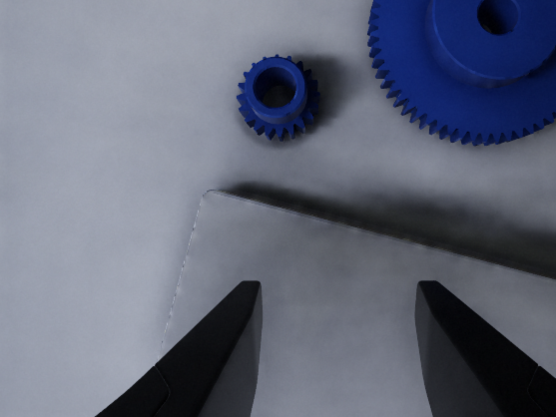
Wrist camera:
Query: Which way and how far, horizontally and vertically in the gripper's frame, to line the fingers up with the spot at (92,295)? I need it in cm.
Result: 6.8 cm left; 1.9 cm down
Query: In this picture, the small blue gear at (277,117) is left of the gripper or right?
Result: Left
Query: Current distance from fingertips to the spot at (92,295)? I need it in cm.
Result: Roughly 7.6 cm
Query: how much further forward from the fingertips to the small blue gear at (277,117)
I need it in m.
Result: Roughly 0.033 m
